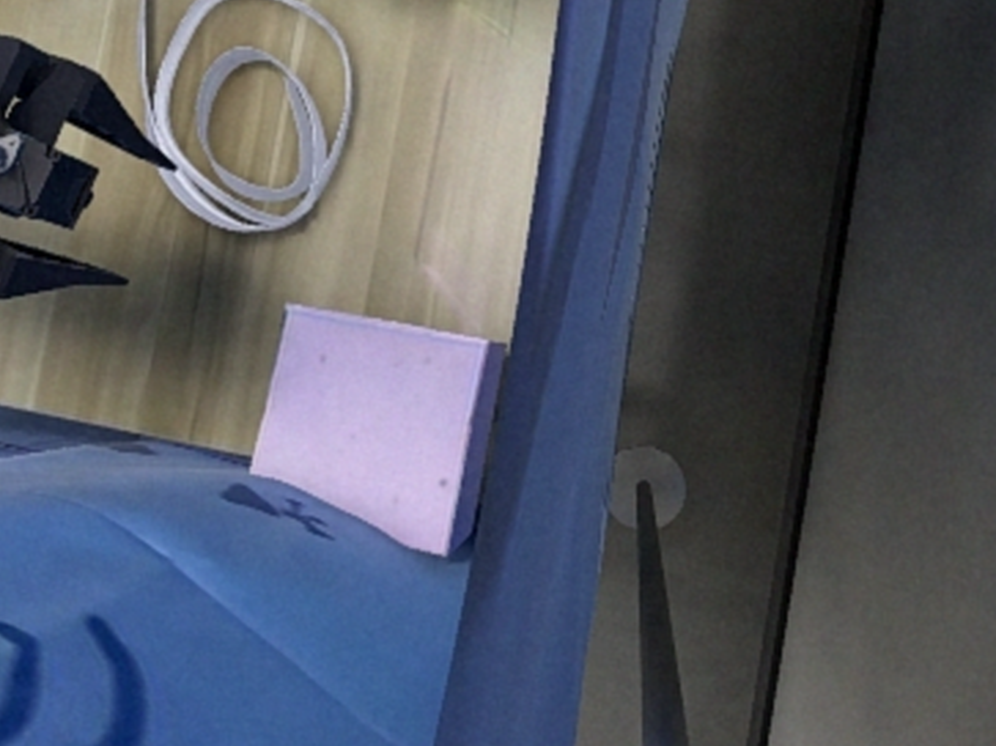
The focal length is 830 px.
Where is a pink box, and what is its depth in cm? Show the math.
Position in the image: (426, 431)
Endpoints: (263, 407), (487, 452)
Span in the image = √((487 - 263)² + (452 - 407)²) = 228 px
Real span ≈ 13.5 cm
Depth = focal length × real span / span in the image = 830 × 13.5 / 228 = 49.1 cm
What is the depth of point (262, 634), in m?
0.314
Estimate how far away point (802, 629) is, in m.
1.020
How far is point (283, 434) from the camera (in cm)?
48.2
